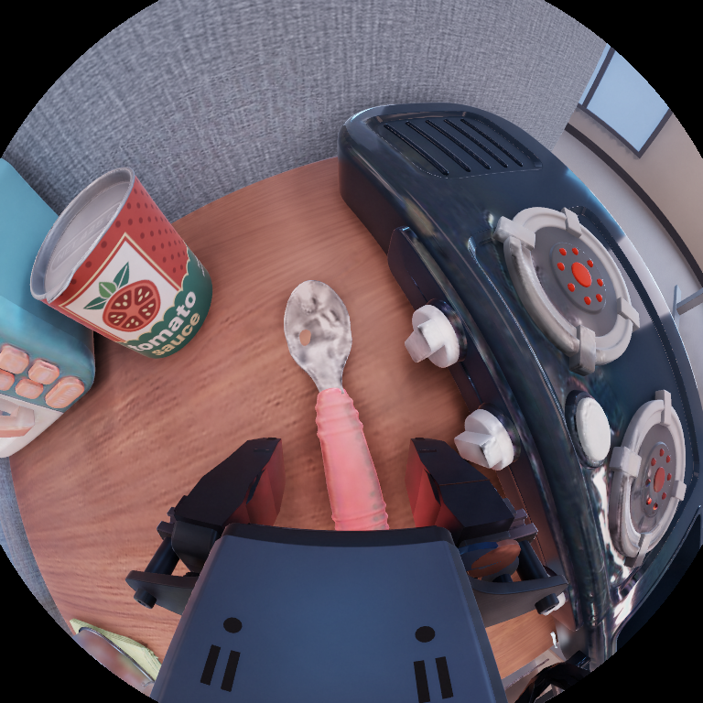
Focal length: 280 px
1. Robot, how far forward along the tool axis is the tomato sauce can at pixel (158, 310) from your fingertips (centimeters)?
1.8 cm.
2. gripper to the spoon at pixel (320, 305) move?? left right up down fwd back
In centimeters, please.
Left: 1.3 cm, up: 5.1 cm, forward: 5.2 cm.
3. How far forward, along the gripper's axis, is the spot at pixel (261, 64) from the tips of the jaws (centimeters)?
4.5 cm.
4. State the distance between the gripper fingertips and the spot at pixel (442, 86). In centimeters, please.
26.9 cm.
5. what's the side-to-side gap from the fingers to the tomato sauce can
In centimeters, please.
Left: 8.2 cm.
6. Is the spot at pixel (115, 376) sitting left or right of the fingertips?
Left.
